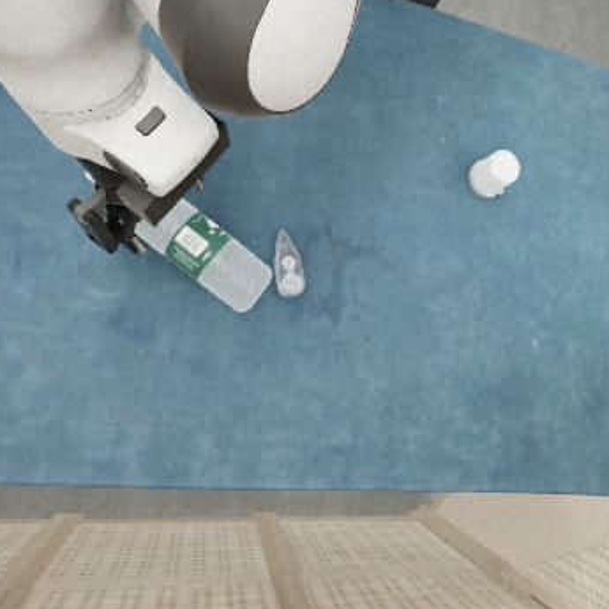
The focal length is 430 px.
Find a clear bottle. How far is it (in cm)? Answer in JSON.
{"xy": [212, 263], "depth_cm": 46.1}
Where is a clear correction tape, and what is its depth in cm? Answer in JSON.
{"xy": [293, 276], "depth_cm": 53.4}
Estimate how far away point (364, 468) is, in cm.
54.9
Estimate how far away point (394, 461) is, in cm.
56.1
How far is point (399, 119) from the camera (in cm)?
61.2
